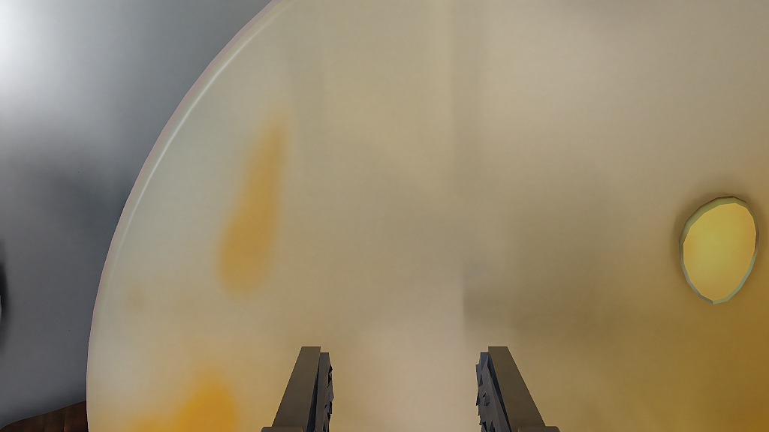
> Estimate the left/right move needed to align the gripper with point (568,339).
From here, 0.051 m right.
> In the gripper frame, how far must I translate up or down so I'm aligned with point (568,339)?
The gripper's vertical error to point (568,339), expressed in its own frame, is 0.016 m down.
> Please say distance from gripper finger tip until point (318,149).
approx 0.070 m
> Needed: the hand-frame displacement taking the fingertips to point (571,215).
It needs 0.049 m right, 0.024 m up and 0.050 m forward.
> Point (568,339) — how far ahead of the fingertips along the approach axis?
0.051 m from the fingertips.
